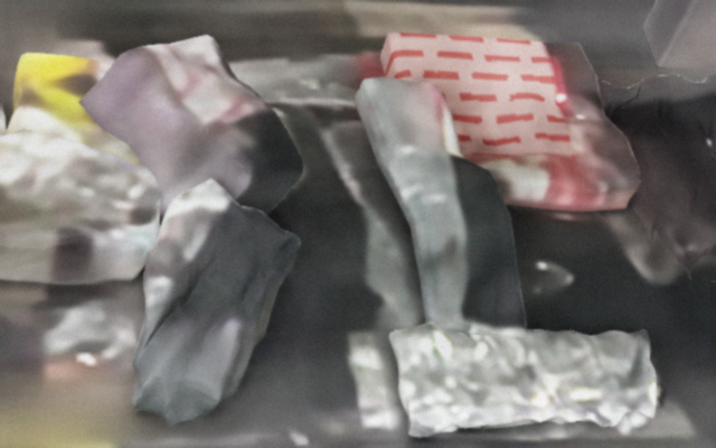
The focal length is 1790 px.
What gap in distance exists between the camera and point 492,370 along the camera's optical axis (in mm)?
1034

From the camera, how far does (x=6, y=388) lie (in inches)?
38.13

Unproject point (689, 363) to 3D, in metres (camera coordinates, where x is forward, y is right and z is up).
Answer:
(1.098, 0.203, -0.085)

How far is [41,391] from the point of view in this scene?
0.972m

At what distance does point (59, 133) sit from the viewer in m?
1.048

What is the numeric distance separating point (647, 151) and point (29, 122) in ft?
1.336

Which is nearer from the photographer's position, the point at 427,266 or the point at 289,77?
the point at 427,266

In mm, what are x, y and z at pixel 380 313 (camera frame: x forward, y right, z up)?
(1054, 13, -52)

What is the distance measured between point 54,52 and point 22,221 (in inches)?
6.91

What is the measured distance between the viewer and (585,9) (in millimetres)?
1290

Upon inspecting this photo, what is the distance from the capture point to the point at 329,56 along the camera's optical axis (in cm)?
118.8

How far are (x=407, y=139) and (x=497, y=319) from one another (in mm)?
121

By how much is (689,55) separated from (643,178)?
0.411 feet

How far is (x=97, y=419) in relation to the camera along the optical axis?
96.8cm

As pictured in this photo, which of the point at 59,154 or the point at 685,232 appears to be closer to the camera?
the point at 59,154

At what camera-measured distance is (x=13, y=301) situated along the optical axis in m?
1.008

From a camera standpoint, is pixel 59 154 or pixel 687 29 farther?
pixel 687 29
